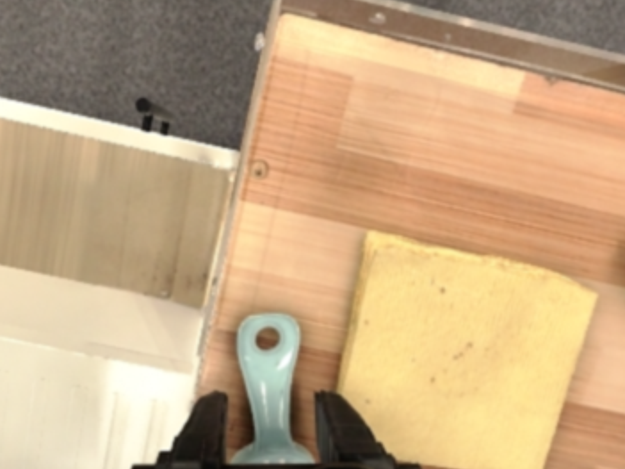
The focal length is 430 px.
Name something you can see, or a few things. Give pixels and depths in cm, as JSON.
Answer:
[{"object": "light blue brush", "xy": [271, 425], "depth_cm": 19.4}, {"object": "folded yellow cloth", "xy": [474, 355], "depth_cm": 21.0}]

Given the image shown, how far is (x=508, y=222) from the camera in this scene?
0.207 meters

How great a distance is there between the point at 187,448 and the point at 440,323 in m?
0.122

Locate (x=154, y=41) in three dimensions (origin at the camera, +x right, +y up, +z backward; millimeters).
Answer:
(-279, 333, -702)

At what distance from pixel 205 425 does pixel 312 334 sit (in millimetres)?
66

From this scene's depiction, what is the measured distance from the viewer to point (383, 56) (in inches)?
7.24

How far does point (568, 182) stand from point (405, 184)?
0.072m

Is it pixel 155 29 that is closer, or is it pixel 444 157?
pixel 444 157

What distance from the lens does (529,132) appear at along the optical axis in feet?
0.657

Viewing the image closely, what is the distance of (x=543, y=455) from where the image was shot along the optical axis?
22.4 cm

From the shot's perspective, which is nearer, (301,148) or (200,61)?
(301,148)

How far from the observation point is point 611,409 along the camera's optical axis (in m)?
0.234

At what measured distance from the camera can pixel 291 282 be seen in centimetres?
19.6

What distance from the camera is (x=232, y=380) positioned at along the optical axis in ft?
0.659

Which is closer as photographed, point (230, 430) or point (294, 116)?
point (294, 116)

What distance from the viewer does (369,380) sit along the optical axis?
0.203m

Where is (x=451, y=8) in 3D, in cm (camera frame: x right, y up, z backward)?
(22.5, 38.5, -77.5)

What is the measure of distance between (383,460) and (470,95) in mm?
147
